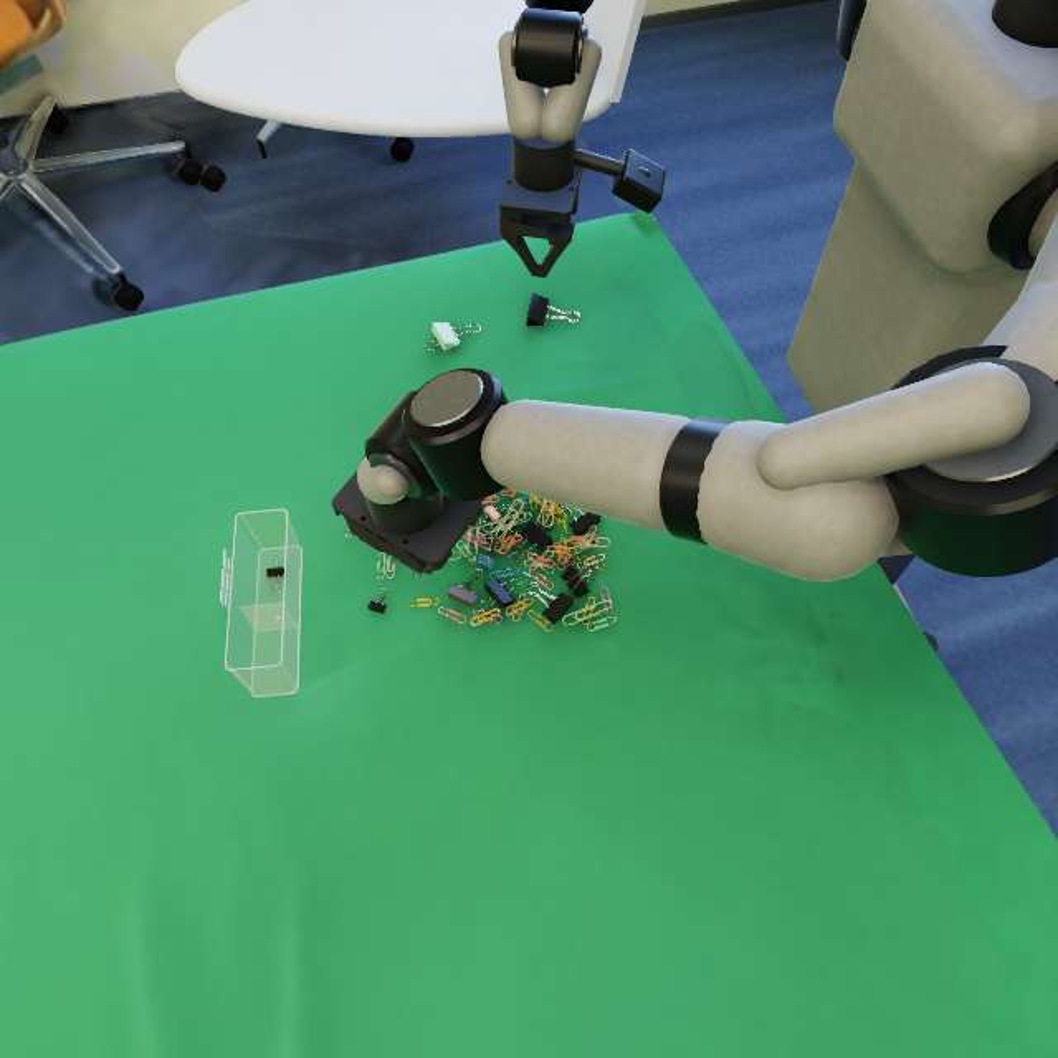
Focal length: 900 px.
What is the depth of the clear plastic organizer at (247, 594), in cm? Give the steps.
Actual span: about 16.1 cm
Edges: (257, 697), (263, 511)
Span in pixels = sqrt((263 - 257)^2 + (697 - 511)^2) = 186 px
Distance = focal length * actual span / span in pixels = 900 * 16.1 / 186 = 77.9 cm
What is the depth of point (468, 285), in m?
1.008
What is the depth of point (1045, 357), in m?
0.382
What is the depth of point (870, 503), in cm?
39.6
